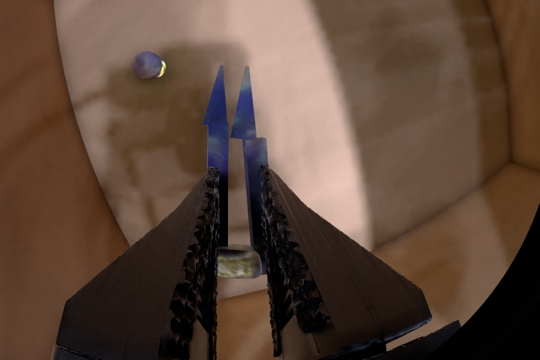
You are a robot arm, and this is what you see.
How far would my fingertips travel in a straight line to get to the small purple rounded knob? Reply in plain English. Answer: The gap is 8.2cm.
